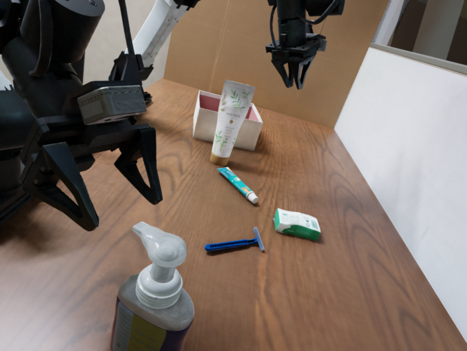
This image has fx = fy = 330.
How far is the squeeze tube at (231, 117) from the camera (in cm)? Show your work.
Actual size ~ 18.5 cm
Opposite edges: (221, 157), (240, 83)
Apparent size = sqrt((240 - 221)**2 + (157 - 83)**2) = 76 px
Depth = focal length * actual size / apparent size = 330 * 18.5 / 76 = 80.3 cm
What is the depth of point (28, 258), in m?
0.446
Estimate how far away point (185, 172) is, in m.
0.773
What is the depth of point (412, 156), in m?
0.823
